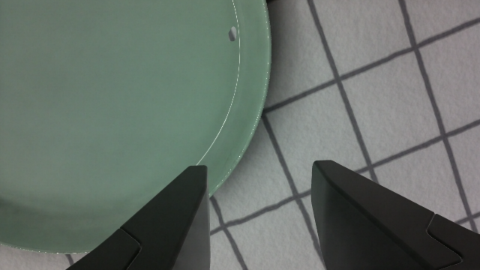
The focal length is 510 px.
Seen from the wrist camera, pixel (206, 85) is offset from the fingertips by 0.013 m to the left.
Taken left-right from the claw, pixel (73, 193) is located 0.078 m to the left.
The distance separating pixel (467, 98) from the fingertips is 0.175 m.
In the pointing direction, the distance still to close between the jaws and pixel (73, 193) is 0.120 m.
